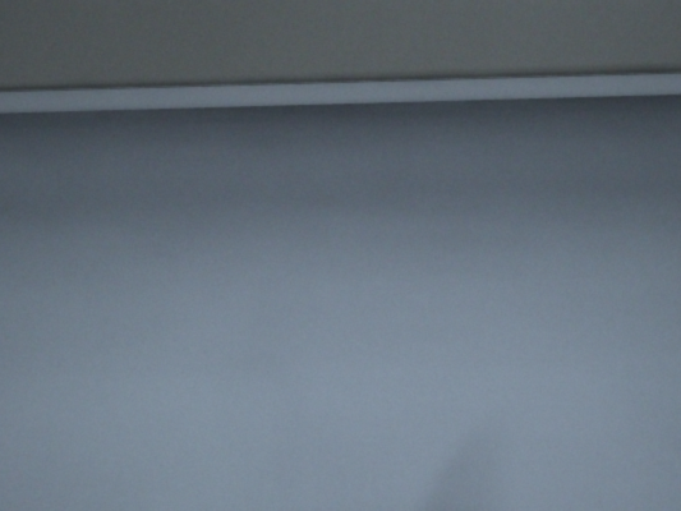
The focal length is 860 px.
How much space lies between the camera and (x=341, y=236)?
0.129 meters

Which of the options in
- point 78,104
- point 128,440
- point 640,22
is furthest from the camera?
point 128,440

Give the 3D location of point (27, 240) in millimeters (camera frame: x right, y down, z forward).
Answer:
(-47, -2, 130)

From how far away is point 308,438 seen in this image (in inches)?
5.23

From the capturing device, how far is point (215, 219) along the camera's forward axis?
0.129 meters

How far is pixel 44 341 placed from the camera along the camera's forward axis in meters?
0.132

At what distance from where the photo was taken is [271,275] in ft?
0.427

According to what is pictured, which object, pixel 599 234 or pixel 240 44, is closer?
pixel 240 44

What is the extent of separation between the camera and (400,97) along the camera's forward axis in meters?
0.117

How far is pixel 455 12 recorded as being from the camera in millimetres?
90

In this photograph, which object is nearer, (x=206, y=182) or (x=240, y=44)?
(x=240, y=44)

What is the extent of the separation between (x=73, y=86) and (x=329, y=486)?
73 millimetres

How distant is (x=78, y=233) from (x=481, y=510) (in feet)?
0.245

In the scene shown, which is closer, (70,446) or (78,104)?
(78,104)

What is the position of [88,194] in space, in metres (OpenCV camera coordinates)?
(-0.037, -0.009, 0.129)

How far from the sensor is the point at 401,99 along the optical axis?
119mm

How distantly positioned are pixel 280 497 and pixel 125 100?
65 mm

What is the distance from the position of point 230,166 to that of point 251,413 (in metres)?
0.038

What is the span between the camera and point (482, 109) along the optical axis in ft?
0.416

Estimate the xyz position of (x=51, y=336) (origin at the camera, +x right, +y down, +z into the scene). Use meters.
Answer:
(-0.044, 0.012, 0.132)

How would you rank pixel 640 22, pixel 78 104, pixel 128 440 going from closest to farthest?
pixel 640 22 → pixel 78 104 → pixel 128 440

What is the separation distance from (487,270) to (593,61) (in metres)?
0.045

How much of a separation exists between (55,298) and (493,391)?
0.222ft
